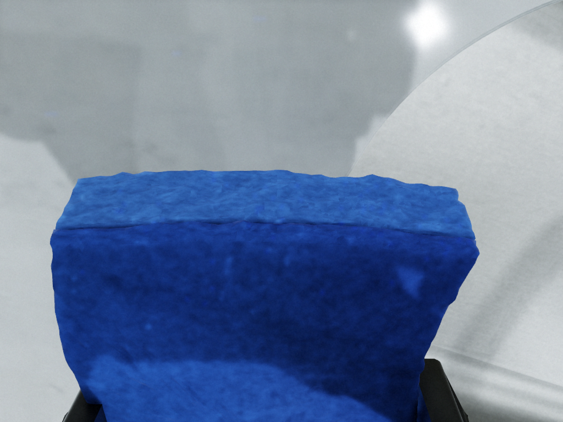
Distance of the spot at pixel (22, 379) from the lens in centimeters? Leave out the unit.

25.2

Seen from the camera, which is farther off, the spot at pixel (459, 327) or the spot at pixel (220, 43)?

spot at pixel (459, 327)

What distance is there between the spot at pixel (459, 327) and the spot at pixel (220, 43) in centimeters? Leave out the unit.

45.1

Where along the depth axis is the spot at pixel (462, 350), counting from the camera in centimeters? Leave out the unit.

58.1

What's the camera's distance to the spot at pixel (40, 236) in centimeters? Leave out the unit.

21.3

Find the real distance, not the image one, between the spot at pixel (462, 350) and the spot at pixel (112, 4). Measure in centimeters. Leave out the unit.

49.0

